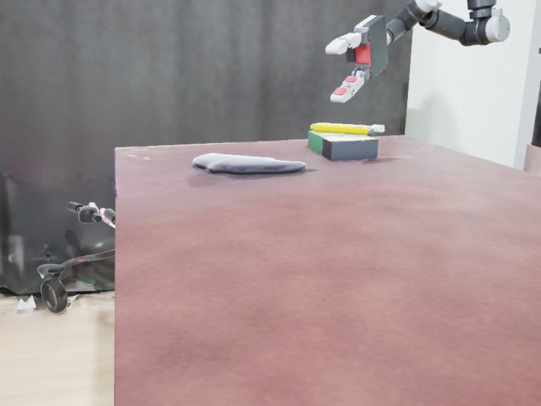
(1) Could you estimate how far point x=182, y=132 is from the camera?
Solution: 92.5 in
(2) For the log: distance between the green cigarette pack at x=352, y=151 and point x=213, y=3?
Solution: 72.1 in
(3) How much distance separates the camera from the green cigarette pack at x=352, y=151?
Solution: 26.4 in
